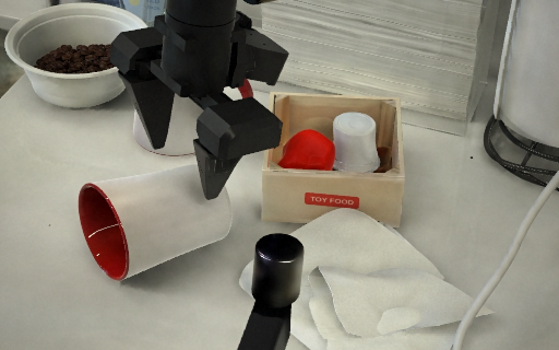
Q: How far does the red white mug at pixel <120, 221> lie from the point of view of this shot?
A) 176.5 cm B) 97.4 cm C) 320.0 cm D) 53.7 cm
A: B)
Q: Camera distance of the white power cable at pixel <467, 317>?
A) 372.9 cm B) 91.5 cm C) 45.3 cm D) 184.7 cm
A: B)
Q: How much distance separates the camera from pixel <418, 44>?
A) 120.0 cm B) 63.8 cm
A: A)
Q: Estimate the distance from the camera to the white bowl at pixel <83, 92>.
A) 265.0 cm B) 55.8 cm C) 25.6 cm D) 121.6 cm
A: D)
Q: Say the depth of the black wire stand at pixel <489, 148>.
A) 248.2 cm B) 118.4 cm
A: B)
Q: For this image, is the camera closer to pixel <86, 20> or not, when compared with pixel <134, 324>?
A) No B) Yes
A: A)
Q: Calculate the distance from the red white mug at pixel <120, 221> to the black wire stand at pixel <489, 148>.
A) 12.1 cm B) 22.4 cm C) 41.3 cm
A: C)
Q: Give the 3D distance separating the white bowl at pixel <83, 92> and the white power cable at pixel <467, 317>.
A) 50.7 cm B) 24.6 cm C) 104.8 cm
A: A)
